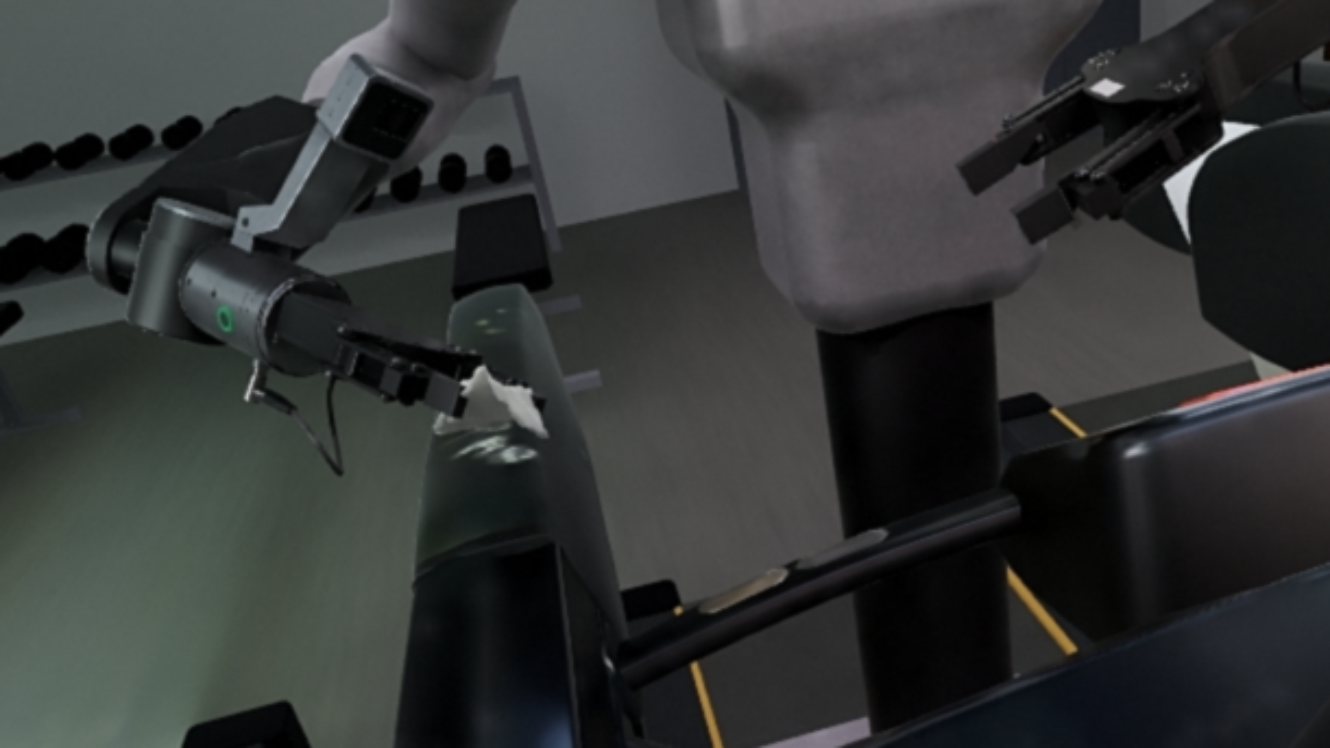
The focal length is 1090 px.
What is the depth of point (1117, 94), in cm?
42.6
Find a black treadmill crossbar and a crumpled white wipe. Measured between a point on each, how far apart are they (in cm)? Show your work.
Black treadmill crossbar: pixel (642, 657), depth: about 54.0 cm
Crumpled white wipe: pixel (480, 387), depth: about 48.8 cm
Offset across the image: about 14.5 cm
Depth offset = 54.0 - 48.8 = 5.2 cm
Distance = sqrt(offset across the image^2 + depth offset^2) = sqrt(14.5^2 + 5.2^2) = 15.4 cm
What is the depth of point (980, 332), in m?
0.760
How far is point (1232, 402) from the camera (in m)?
0.442
